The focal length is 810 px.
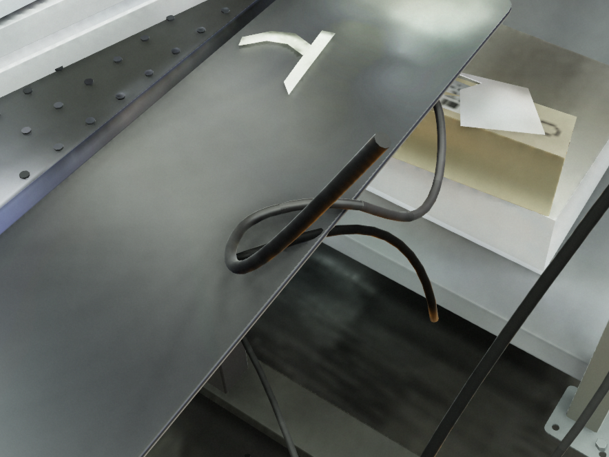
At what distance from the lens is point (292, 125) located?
46.9cm

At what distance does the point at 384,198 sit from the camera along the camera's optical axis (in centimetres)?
125.7

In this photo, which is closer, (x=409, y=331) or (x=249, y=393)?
(x=249, y=393)

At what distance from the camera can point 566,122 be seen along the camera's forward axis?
40.25 inches

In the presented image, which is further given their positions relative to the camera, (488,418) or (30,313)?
(488,418)

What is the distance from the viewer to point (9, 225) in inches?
16.76

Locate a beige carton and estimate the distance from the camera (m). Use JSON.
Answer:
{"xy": [490, 154], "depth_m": 1.042}

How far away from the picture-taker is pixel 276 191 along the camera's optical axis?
43.5cm

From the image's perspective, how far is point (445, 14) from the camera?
1.755 ft

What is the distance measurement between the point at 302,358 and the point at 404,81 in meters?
0.77

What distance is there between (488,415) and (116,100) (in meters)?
0.83

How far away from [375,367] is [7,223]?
32.83 inches

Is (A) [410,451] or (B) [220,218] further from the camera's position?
(A) [410,451]

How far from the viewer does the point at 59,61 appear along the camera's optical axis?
1.595 feet

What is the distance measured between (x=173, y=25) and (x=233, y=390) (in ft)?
2.14

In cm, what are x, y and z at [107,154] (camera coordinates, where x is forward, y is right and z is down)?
(45.9, -11.2, -4.2)

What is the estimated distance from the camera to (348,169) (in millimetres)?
238

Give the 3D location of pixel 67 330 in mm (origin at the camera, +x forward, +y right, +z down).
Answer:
(382, -112, 48)
